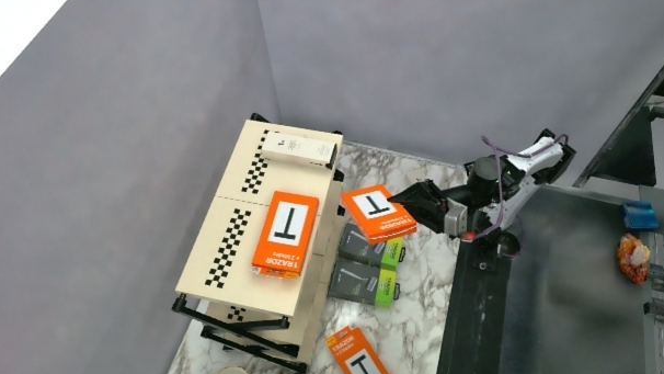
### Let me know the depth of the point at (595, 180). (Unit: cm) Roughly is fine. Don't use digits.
two hundred forty-four centimetres

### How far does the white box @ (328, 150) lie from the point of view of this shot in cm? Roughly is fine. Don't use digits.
one hundred eight centimetres

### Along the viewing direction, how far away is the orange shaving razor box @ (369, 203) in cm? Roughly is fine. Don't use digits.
ninety-nine centimetres

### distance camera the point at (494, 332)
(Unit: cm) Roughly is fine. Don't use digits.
one hundred thirty-one centimetres

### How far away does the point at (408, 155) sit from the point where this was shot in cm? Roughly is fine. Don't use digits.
one hundred sixty-six centimetres

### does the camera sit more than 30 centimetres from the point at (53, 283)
yes

